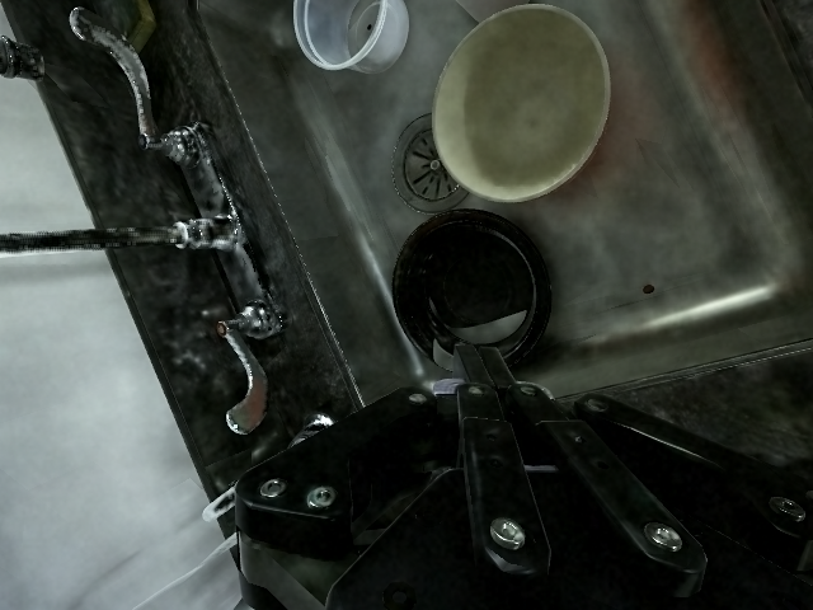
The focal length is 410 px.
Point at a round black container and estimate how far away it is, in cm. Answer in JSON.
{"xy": [473, 275], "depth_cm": 48.3}
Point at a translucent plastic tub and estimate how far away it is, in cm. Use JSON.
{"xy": [327, 52], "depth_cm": 47.5}
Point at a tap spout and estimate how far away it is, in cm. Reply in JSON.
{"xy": [38, 239], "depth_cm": 30.2}
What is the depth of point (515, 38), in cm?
35.8
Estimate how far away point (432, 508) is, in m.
0.079
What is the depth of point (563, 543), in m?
0.073
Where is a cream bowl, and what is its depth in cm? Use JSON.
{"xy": [548, 125], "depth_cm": 39.3}
